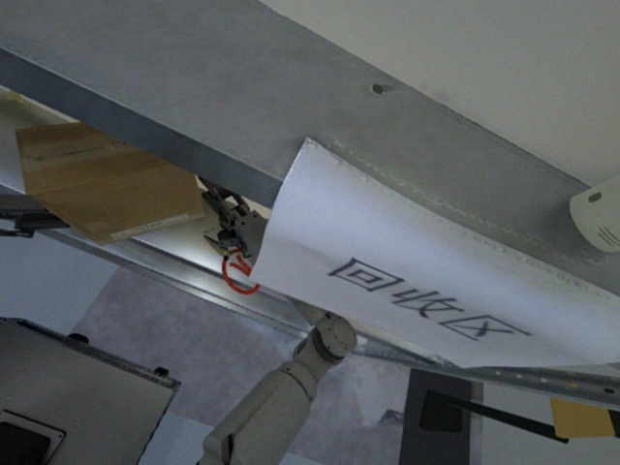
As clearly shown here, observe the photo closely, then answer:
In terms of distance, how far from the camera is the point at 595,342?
18.4 cm

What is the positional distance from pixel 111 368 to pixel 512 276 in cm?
100.6

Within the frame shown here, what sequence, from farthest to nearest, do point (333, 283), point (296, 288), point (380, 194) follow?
point (296, 288)
point (333, 283)
point (380, 194)

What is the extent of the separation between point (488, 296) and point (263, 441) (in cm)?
23.6

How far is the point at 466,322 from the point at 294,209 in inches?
7.18

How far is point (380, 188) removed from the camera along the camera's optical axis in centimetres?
17.0

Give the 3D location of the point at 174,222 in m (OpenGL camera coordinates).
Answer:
(-0.274, 0.021, -0.506)

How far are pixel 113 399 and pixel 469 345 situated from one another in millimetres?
946

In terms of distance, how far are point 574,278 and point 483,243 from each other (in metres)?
0.09

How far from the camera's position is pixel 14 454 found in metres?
0.56

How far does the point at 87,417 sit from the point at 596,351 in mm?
1069

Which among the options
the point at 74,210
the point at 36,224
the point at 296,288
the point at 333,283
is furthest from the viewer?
the point at 36,224

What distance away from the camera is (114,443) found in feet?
2.27

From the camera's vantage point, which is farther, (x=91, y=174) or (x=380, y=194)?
(x=91, y=174)

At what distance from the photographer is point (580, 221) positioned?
221 millimetres

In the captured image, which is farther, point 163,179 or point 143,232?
point 143,232

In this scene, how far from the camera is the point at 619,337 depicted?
0.18 m

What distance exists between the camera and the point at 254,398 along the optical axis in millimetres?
270

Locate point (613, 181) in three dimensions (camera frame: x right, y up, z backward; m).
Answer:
(0.254, 0.043, -0.208)

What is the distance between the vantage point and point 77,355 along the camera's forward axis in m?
0.74

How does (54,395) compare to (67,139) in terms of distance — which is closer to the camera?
(67,139)

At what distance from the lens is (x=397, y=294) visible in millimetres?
214

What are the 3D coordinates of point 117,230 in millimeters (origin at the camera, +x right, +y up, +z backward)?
(-341, 4, -442)
